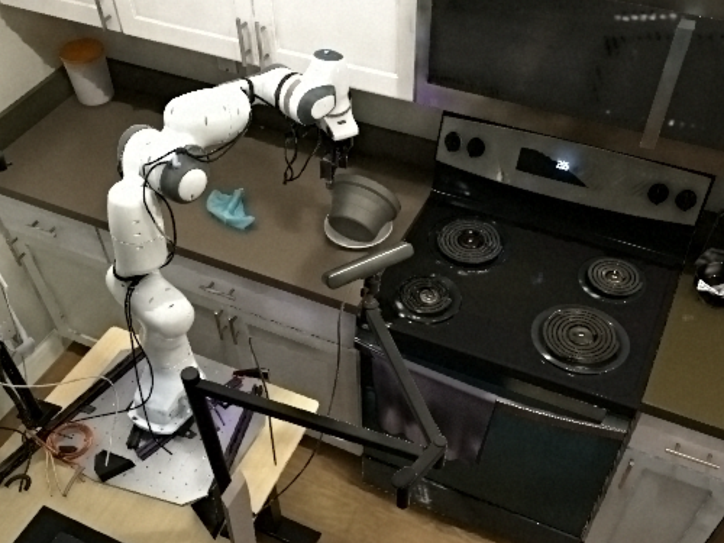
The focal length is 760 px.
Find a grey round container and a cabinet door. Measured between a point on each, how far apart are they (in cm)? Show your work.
Grey round container: at (358, 216), depth ≈ 210.3 cm
Cabinet door: at (650, 520), depth ≈ 220.9 cm
Difference in the image plane ≈ 120.6 cm
Depth difference = 220.9 - 210.3 = 10.6 cm
Distance = √(difference in the image plane² + depth difference²) = √(120.6² + 10.6²) = 121.1 cm
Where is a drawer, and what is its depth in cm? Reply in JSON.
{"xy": [723, 453], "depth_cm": 186.8}
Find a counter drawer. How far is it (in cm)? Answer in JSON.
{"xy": [281, 310], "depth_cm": 227.8}
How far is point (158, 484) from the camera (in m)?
1.869
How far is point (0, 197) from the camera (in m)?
2.534
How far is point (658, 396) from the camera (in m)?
1.860
